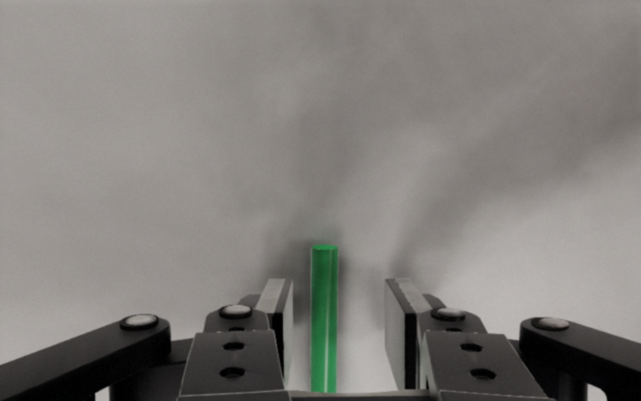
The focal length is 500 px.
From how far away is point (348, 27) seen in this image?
0.145m

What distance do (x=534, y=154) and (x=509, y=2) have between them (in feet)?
0.146

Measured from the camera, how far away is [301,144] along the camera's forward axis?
0.148m

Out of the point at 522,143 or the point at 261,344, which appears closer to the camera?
the point at 261,344

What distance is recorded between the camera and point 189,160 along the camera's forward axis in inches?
5.84

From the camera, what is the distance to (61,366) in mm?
77

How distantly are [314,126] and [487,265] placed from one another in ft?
0.219

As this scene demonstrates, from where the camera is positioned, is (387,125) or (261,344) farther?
(387,125)

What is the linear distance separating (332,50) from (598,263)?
0.334ft

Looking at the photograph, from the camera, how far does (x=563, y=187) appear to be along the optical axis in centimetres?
14.9

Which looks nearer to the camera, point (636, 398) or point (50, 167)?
point (636, 398)

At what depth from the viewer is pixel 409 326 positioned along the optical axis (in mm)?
109

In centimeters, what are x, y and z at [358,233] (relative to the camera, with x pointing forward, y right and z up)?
(15.0, 1.1, -1.0)

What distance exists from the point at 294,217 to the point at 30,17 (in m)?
0.095

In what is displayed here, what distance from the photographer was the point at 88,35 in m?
0.145

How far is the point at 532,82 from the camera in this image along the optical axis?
147 mm

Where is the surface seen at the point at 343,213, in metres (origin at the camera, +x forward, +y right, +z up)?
(0.150, 0.007, -0.004)
